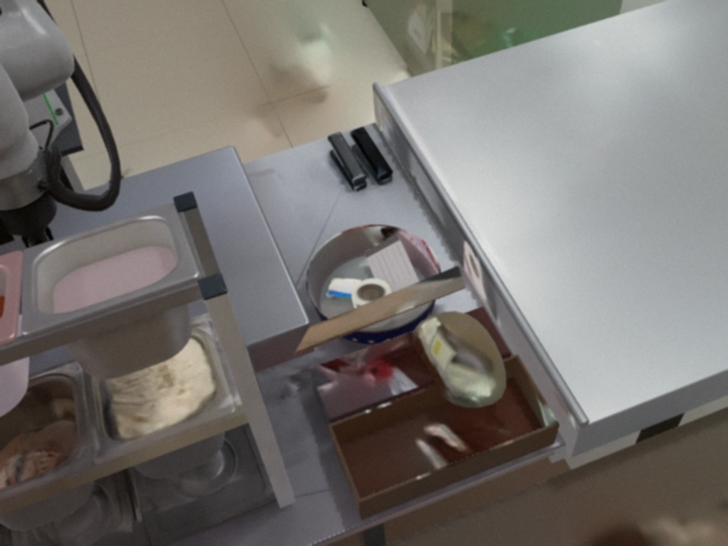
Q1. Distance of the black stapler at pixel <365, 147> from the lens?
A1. about 1.433 m

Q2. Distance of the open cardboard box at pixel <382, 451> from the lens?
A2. about 1.118 m

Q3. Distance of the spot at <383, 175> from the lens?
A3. about 1.411 m

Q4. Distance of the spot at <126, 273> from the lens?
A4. about 0.843 m

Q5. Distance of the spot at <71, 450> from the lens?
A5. about 0.998 m

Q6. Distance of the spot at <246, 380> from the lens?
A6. about 0.834 m

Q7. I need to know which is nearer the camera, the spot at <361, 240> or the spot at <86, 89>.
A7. the spot at <86, 89>

